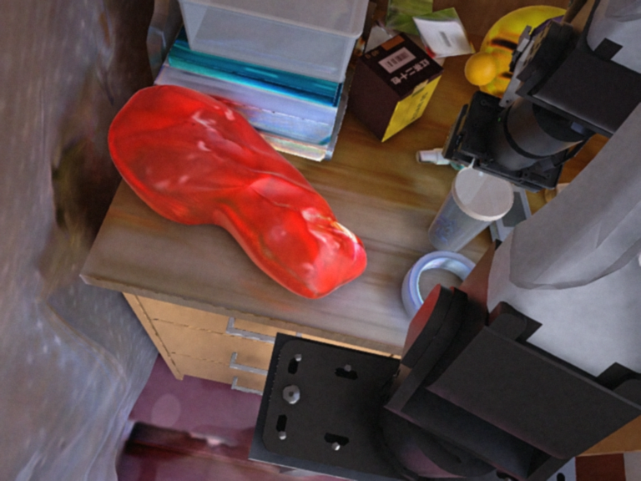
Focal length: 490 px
- Quick one: depth of the red plastic bag at pixel (x=179, y=173)?
- 49.9 centimetres
- I'd like the distance from the camera to the surface at (x=78, y=260).
- 67.6 centimetres
- Do you think the desk drawer at pixel (x=241, y=351) or the white tape roll at pixel (x=458, y=260) is closer to the camera?
- The white tape roll
- How far away does the clear storage box at pixel (x=315, y=53) sit from the point where this was shot?
- 53.2 centimetres
- Find the real distance, not the image one, between the desk drawer at pixel (x=241, y=351) and the clear storage box at pixel (x=315, y=53).
- 51.5 centimetres
- From where the camera sits, does the surface at (x=386, y=450) lie nearer than the surface at (x=310, y=127)?
- Yes
